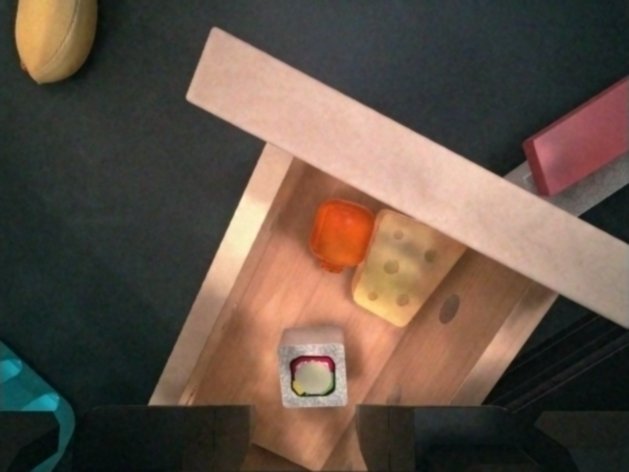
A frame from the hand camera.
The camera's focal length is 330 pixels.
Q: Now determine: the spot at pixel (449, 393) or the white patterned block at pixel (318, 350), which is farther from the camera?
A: white patterned block at pixel (318, 350)
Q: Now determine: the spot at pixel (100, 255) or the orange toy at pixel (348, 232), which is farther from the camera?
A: spot at pixel (100, 255)
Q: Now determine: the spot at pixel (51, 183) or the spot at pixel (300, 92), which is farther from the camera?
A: spot at pixel (51, 183)
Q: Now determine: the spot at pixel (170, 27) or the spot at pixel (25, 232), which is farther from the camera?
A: spot at pixel (25, 232)
